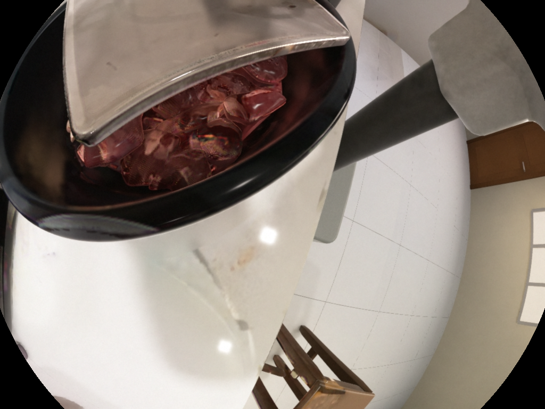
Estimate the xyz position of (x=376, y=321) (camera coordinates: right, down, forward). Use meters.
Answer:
(0.839, 0.947, 1.288)

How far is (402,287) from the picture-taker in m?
1.394

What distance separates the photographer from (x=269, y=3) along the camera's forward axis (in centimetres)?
10.8

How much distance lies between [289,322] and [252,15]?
1332 mm

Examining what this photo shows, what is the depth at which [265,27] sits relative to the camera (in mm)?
103

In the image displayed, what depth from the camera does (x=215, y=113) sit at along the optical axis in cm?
16.0

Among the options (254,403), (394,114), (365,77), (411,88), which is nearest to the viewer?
(411,88)

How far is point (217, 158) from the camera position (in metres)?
0.156

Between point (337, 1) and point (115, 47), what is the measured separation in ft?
1.696

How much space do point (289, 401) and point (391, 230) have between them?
159.8 cm

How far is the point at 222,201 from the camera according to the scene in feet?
0.314

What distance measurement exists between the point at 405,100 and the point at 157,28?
0.415 m

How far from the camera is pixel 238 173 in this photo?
9.8cm

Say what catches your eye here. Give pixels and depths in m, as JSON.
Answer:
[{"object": "brown wooden seat", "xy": [351, 390], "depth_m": 0.366}, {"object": "red meat chunk", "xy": [254, 100], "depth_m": 0.159}]

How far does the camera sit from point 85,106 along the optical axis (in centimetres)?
6.8

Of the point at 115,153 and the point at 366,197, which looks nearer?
the point at 115,153

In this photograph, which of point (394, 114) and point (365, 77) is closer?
point (394, 114)

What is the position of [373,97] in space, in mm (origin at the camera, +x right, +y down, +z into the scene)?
(924, -977, 1501)
